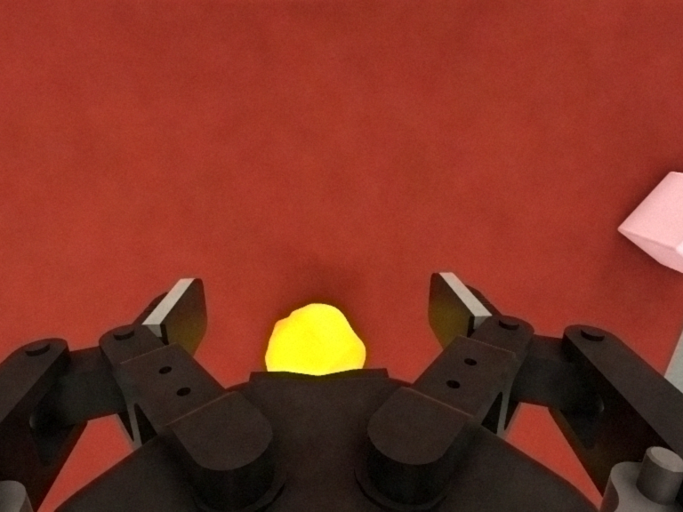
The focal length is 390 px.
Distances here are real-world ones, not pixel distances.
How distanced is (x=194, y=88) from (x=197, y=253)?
10.9cm

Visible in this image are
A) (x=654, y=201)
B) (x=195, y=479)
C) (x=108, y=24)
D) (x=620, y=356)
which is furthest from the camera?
(x=654, y=201)

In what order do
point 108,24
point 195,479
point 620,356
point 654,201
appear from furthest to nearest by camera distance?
point 654,201 > point 108,24 > point 620,356 > point 195,479

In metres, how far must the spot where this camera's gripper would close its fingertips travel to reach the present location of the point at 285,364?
0.108

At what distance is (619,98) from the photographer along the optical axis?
0.850ft

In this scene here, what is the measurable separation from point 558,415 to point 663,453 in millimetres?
39

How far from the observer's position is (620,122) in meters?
0.264

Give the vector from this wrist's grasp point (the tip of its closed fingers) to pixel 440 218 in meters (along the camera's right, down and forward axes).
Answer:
(0.079, -0.041, 0.124)

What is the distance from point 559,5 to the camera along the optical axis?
0.238 metres

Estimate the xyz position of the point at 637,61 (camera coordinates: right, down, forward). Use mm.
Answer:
(184, -122, 253)

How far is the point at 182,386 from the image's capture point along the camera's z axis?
0.071 meters

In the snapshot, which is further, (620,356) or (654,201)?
(654,201)

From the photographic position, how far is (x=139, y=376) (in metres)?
0.074

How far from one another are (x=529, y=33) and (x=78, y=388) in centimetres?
28.7

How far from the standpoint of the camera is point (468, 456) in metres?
0.065

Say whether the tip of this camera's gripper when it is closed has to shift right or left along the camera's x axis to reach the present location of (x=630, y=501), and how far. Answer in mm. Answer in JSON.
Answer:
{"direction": "right", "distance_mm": 57}

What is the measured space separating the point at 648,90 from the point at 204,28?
0.923ft

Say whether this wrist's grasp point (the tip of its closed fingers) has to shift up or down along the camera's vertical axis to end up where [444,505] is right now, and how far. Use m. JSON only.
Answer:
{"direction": "down", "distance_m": 0.022}

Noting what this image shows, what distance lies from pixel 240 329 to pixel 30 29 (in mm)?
230

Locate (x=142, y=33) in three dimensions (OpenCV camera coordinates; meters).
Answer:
(-0.119, -0.133, 0.225)

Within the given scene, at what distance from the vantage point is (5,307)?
27.5 cm

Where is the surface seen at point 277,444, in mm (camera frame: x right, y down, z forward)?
(-11, 33, 67)

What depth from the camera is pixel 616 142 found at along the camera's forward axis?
0.881 ft

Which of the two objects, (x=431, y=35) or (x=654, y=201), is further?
(x=654, y=201)

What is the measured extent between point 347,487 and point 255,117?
231 mm

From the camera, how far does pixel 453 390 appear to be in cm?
7.2

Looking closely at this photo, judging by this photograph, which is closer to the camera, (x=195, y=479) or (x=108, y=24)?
(x=195, y=479)
